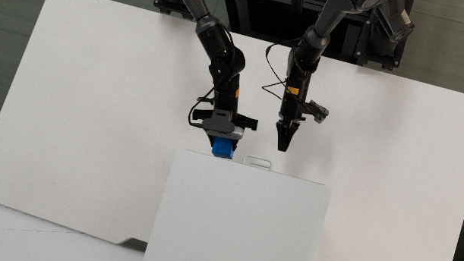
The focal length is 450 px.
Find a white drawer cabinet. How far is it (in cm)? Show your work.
Position in the image: (244, 246)
Edges: (161, 200), (317, 246)
Apparent size = sqrt((317 - 161)**2 + (246 - 200)**2) = 163 px
Actual size ~ 33.9 cm
Depth = focal length * actual size / apparent size = 450 * 33.9 / 163 = 93.6 cm
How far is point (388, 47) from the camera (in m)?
1.163
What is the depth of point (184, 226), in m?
0.930
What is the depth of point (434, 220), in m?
1.208
